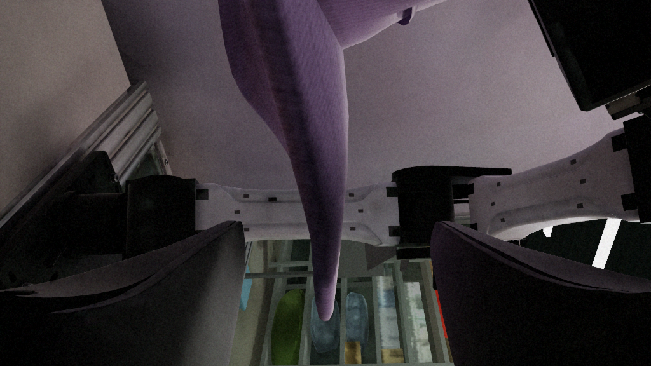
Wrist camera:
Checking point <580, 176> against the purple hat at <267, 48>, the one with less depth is the purple hat at <267, 48>.
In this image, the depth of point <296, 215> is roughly 17in.
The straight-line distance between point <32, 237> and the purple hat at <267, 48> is 17in.
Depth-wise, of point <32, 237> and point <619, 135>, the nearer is point <619, 135>.
